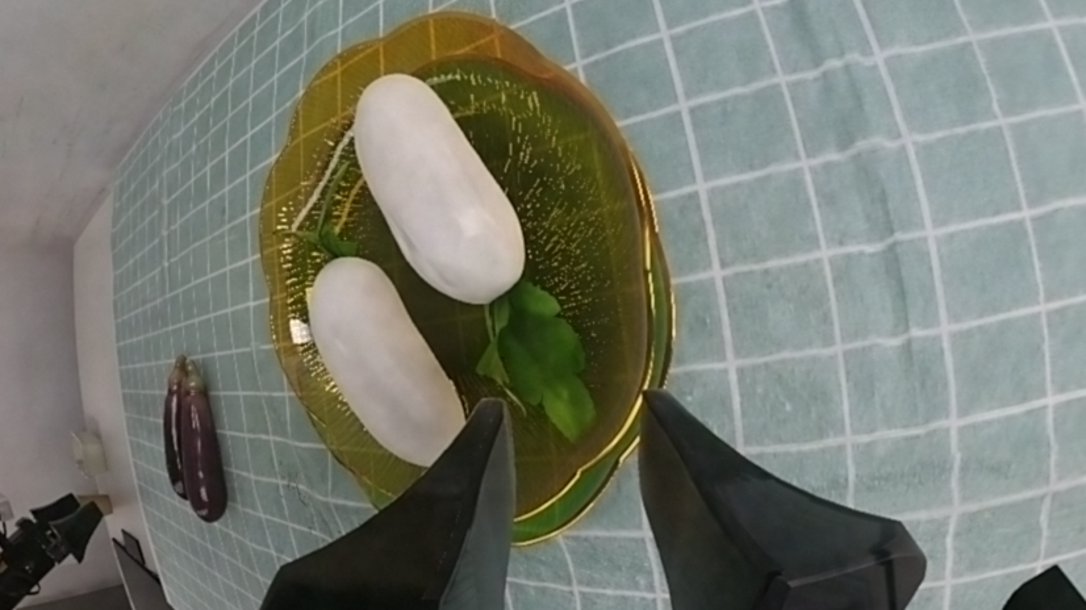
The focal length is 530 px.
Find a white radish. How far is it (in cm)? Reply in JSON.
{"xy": [464, 247], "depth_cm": 20.7}
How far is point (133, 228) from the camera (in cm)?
61.5
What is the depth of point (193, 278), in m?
0.473
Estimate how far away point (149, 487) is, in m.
0.605
